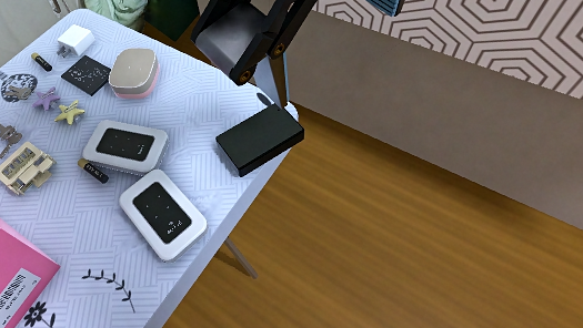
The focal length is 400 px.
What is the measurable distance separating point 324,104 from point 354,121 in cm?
10.1

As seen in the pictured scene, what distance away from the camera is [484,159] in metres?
1.116

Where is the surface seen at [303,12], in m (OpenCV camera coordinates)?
(0.004, -0.066, 0.170)

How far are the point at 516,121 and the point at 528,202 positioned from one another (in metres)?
0.295

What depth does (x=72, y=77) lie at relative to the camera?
1.611ft

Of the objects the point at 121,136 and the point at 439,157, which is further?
the point at 439,157

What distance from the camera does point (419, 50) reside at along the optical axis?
0.929m

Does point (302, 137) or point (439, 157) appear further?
point (439, 157)

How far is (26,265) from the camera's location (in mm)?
329

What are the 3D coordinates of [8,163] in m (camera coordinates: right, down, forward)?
(-0.318, 0.000, 0.402)

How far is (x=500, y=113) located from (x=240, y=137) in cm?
74.1

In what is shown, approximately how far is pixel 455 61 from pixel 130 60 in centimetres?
70.2

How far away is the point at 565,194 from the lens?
1.083 meters

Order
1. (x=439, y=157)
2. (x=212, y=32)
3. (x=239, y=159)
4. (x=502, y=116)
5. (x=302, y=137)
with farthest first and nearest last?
(x=439, y=157)
(x=502, y=116)
(x=302, y=137)
(x=239, y=159)
(x=212, y=32)

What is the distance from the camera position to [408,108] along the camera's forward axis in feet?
3.599

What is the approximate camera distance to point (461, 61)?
0.904 m

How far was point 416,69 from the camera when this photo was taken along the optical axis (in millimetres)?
976
